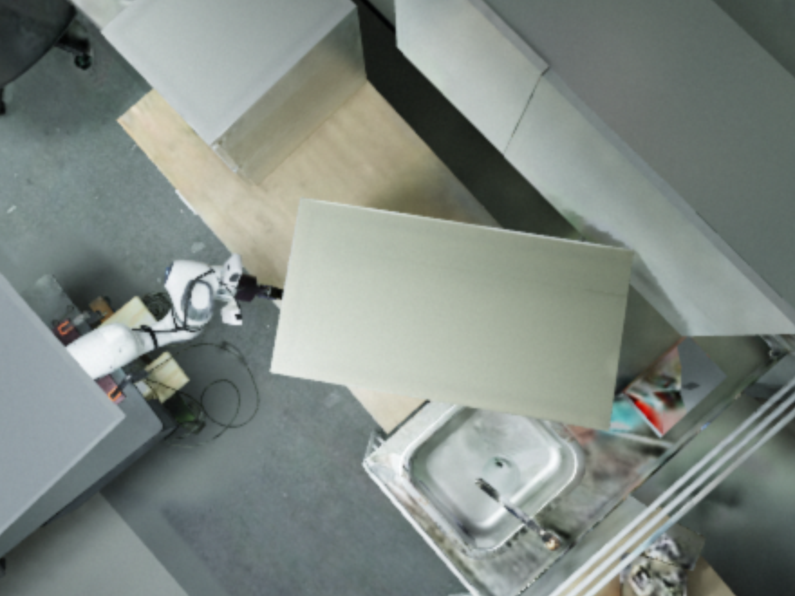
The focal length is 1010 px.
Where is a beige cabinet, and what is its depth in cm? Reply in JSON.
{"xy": [535, 351], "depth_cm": 212.1}
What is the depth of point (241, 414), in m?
3.802
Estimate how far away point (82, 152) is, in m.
3.967
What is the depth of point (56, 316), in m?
3.106
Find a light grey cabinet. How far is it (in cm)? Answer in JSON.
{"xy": [235, 9], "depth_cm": 235.1}
